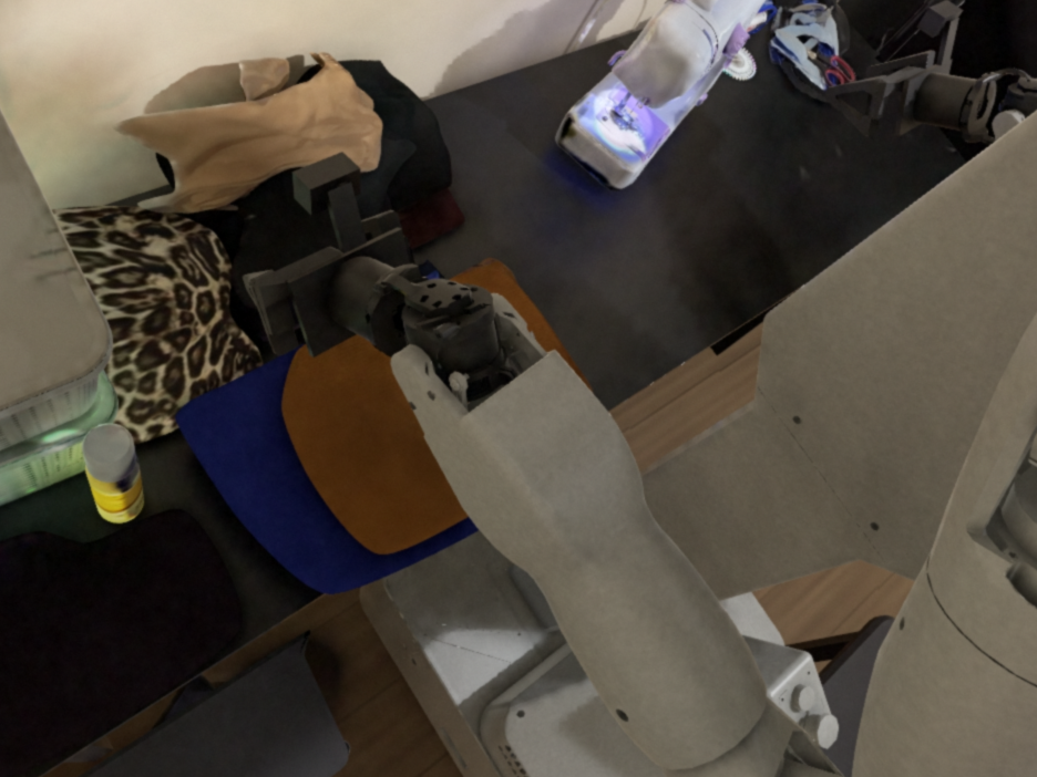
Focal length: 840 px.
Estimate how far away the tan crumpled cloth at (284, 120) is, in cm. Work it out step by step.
Real span ≈ 21.4 cm
Edges: (164, 156), (370, 96)
Apparent span = √((370 − 164)² + (156 − 96)²) = 215 px
Depth = focal length × real span / apparent span = 840 × 21.4 / 215 = 83.6 cm
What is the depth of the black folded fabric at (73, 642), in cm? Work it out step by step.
Real span ≈ 17.3 cm
Edges: (19, 534), (114, 724)
Apparent span = √((114 − 19)² + (724 − 534)²) = 212 px
Depth = focal length × real span / apparent span = 840 × 17.3 / 212 = 68.5 cm
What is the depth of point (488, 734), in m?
1.23
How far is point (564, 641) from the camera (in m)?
1.37
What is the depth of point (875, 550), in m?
0.70
